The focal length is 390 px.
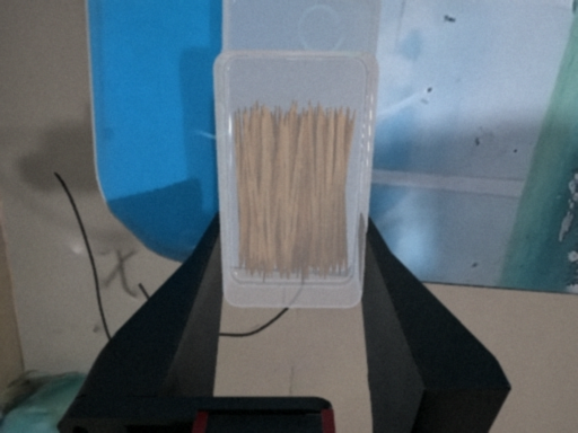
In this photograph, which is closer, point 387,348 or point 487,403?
point 487,403

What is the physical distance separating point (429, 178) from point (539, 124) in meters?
0.058

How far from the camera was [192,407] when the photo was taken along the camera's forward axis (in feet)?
0.285

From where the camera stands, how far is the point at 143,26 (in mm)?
177

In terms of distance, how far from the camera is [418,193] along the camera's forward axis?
20.3 centimetres

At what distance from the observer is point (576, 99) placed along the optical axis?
0.190m

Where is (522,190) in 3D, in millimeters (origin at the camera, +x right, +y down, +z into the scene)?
(122, -14, 204)

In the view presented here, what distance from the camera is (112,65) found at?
182mm

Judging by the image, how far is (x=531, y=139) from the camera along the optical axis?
0.196 metres

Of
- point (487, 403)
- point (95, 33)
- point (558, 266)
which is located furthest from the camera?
point (558, 266)

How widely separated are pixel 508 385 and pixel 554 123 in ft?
0.512

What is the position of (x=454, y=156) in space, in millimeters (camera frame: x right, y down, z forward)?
(84, -31, 198)

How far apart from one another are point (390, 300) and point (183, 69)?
0.140 meters

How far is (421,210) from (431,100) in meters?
0.056

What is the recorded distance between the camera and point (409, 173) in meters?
0.200

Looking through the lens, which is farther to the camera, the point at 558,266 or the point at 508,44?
the point at 558,266

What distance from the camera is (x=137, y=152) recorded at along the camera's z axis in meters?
0.194
